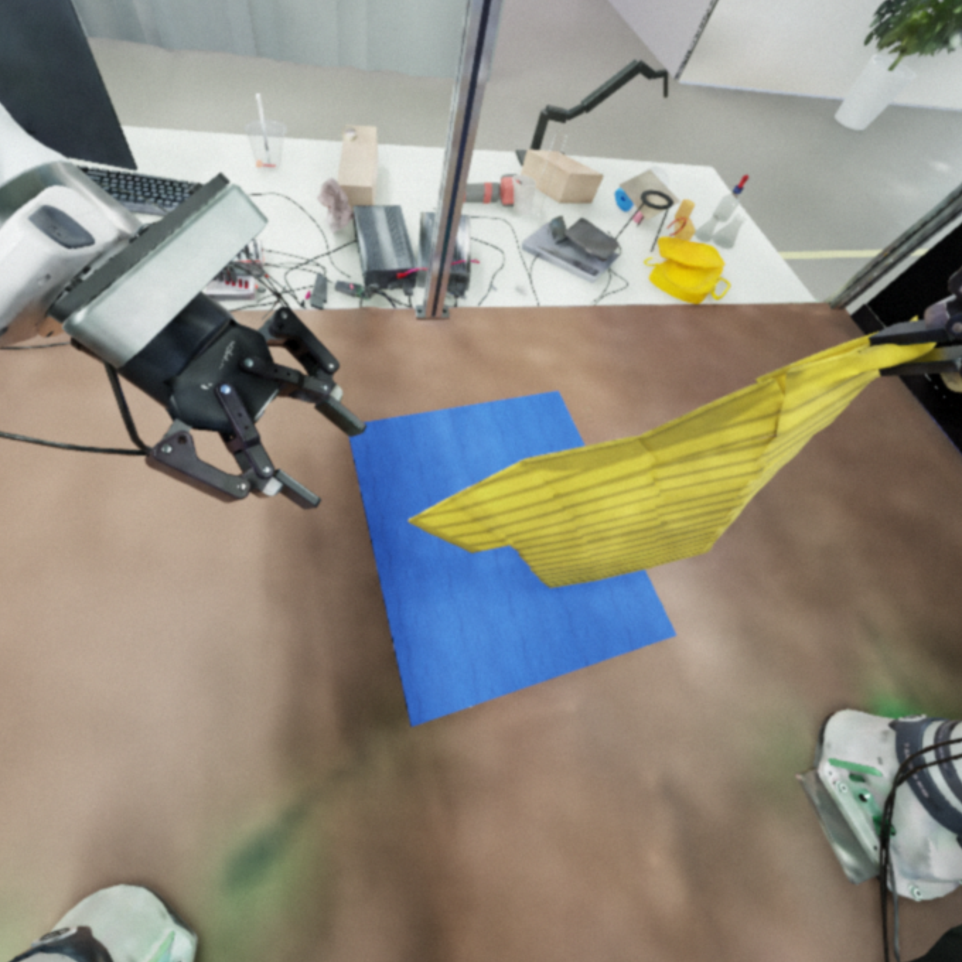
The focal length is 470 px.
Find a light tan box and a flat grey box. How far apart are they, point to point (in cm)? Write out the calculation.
Light tan box: pixel (358, 171), depth ~ 120.6 cm
Flat grey box: pixel (560, 258), depth ~ 125.9 cm
Difference across the image ~ 56.8 cm
Depth difference = 125.9 - 120.6 = 5.3 cm
Distance = sqrt(difference across the image**2 + depth difference**2) = sqrt(56.8**2 + 5.3**2) = 57.0 cm
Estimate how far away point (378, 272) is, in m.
1.085
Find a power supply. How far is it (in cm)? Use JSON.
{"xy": [391, 251], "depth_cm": 112.0}
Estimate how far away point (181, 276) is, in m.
0.226
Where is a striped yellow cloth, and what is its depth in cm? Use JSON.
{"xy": [562, 511], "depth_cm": 43.0}
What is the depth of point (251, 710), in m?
0.659
